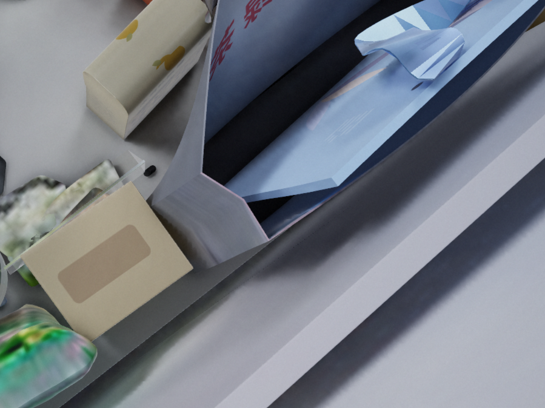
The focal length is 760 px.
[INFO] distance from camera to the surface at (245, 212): 40.8 cm
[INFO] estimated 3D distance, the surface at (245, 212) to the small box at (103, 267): 16.7 cm
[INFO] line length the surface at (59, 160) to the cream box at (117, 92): 12.4 cm
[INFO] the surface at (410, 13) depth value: 50.6 cm
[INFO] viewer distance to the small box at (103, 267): 53.3 cm
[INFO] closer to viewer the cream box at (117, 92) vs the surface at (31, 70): The cream box at (117, 92)
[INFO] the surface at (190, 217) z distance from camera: 51.3 cm
